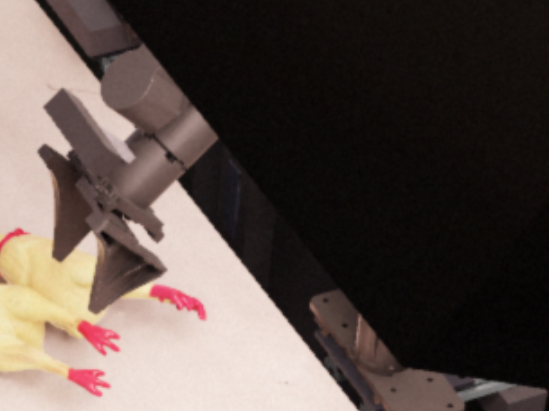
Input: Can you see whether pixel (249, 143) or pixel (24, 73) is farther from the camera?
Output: Pixel (24, 73).
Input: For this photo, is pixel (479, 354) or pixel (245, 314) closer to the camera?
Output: Pixel (479, 354).
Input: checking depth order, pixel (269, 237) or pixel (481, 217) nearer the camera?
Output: Pixel (481, 217).
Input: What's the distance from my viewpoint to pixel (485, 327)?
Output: 2.34 m.
